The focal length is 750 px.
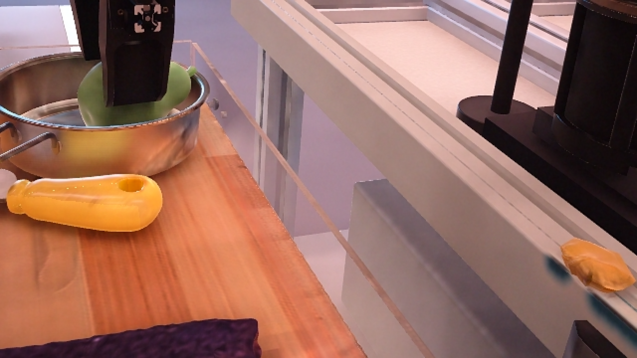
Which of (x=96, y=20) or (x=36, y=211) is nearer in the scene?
(x=36, y=211)

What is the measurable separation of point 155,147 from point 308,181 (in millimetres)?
1114

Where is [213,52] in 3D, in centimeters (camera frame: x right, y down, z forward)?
(-28.9, -35.0, 205.4)

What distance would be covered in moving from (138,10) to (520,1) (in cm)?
29.5

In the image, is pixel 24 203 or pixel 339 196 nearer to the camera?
pixel 24 203

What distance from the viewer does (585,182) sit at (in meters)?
0.367

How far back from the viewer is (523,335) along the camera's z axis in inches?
20.96

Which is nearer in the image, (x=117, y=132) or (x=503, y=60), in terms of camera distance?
(x=117, y=132)

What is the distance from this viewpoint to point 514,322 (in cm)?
54.5

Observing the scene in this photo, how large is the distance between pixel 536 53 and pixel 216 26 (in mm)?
1762

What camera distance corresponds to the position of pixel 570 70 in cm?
36.5

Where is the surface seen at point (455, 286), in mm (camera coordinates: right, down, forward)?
(106, 84, 579)

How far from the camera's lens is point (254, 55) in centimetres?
205.8

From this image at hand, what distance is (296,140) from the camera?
30.86 inches

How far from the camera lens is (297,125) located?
2.545 feet

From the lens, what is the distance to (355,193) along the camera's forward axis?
0.718m

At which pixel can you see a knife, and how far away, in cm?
[127, 206], 27.3 cm

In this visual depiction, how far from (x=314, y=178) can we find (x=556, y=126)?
1073mm
